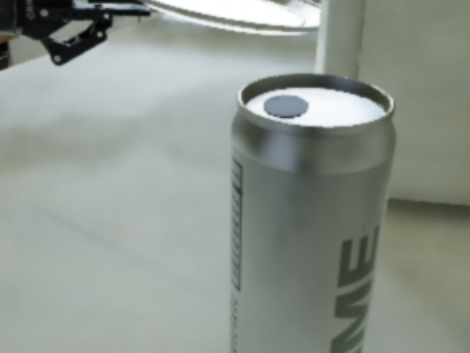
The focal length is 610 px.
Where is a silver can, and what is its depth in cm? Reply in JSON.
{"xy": [318, 216], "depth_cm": 19.7}
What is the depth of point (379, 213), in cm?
21.1
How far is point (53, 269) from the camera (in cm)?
37.7
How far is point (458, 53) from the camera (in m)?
0.39
